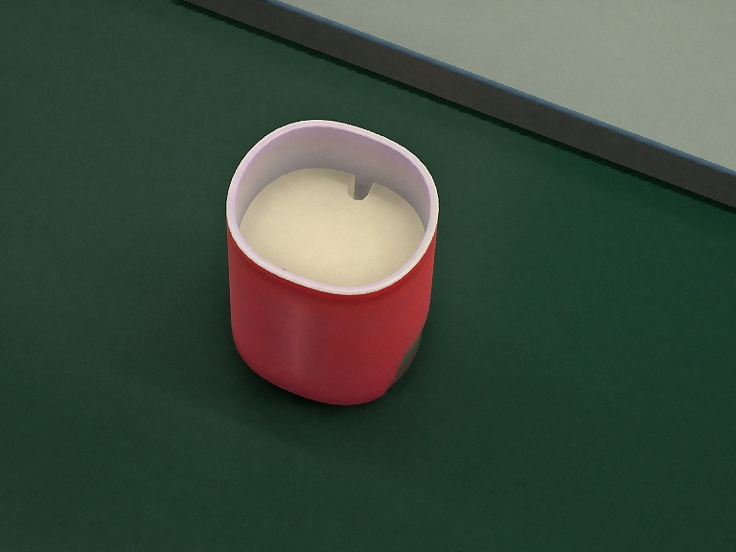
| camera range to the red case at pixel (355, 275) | 40.1 cm |
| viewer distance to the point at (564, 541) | 40.8 cm |
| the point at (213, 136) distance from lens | 44.1 cm |
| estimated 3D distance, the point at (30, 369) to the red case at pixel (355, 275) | 5.5 cm |
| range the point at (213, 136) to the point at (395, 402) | 5.5 cm |
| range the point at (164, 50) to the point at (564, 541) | 10.6 cm |
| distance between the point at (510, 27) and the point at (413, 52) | 1.6 cm |
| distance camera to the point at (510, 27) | 44.2 cm |
